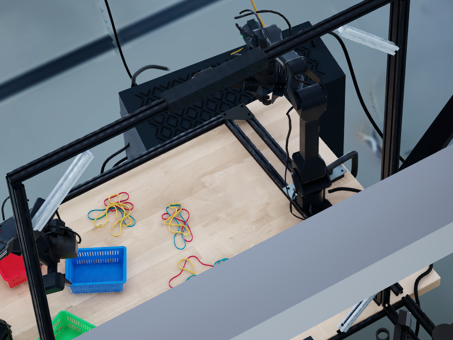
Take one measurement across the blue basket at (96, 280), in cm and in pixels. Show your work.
Actual span ≈ 15.4 cm
Edges: (65, 271), (126, 268)
Span in the image = √((126 - 65)² + (271 - 268)²) = 61 px
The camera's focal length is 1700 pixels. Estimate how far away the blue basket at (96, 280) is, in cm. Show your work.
Distance = focal length × actual span / span in the image = 1700 × 15.4 / 61 = 429.2 cm
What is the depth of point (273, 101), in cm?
445.6
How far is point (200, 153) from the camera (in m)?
4.541
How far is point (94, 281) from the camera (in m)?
4.292
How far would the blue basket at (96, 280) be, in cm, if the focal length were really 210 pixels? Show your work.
Distance = focal length × actual span / span in the image = 210 × 15.4 / 61 = 53.0 cm
